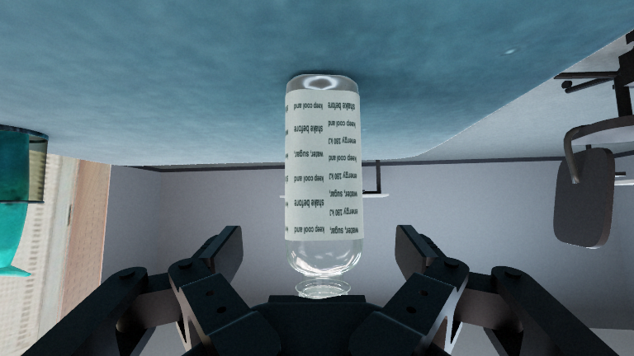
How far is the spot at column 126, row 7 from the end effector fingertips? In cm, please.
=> approximately 15.6 centimeters
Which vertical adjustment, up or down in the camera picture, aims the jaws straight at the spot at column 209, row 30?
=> up
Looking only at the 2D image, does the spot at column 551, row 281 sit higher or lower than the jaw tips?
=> lower
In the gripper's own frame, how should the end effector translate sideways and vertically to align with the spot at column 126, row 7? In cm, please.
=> left: 9.7 centimeters, up: 12.2 centimeters
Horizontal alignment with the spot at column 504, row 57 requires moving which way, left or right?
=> right
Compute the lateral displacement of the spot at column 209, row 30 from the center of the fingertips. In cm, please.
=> left: 6.4 centimeters
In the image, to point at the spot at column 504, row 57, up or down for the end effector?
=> up
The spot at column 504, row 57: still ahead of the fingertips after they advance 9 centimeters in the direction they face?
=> no
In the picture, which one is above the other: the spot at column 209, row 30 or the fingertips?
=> the spot at column 209, row 30
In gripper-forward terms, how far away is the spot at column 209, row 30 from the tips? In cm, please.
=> approximately 2.5 centimeters
